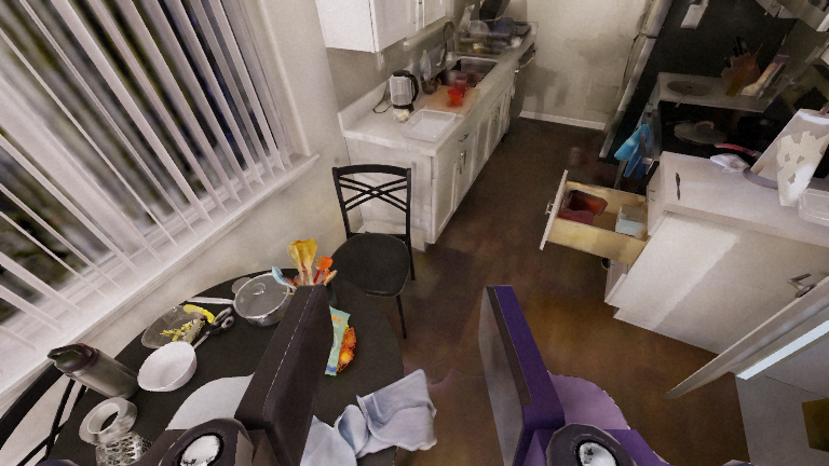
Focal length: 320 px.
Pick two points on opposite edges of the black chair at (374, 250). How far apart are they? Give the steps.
Actual size ~ 47.9 cm
Edge pixels: (336, 249), (412, 251)
Apparent size = sqrt((412 - 336)**2 + (251 - 249)**2) = 76 px
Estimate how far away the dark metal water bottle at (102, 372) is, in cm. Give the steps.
Actual size ~ 27.9 cm
Edge pixels: (53, 348), (137, 390)
Apparent size = sqrt((137 - 53)**2 + (390 - 348)**2) = 94 px
Depth = focal length * actual size / apparent size = 320 * 27.9 / 94 = 95.0 cm
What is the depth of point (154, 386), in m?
1.039
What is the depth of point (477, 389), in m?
1.710
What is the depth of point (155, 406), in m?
1.026
